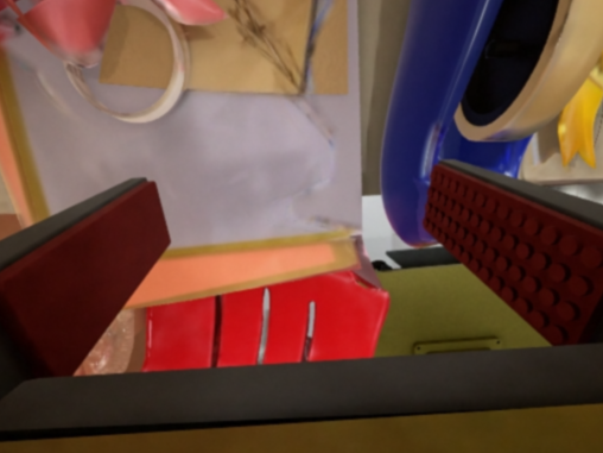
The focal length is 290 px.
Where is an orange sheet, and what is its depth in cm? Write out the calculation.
Location: (264, 264)
Edge pixels: (235, 248), (241, 290)
Apparent size = √((241 − 235)² + (290 − 248)²) = 42 px
Actual size ≈ 3.9 cm
Depth = focal length × actual size / apparent size = 290 × 3.9 / 42 = 26.9 cm
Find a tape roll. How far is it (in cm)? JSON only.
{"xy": [164, 105], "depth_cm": 21.1}
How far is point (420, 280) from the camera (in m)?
0.59
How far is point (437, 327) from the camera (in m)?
0.61
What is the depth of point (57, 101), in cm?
23.0
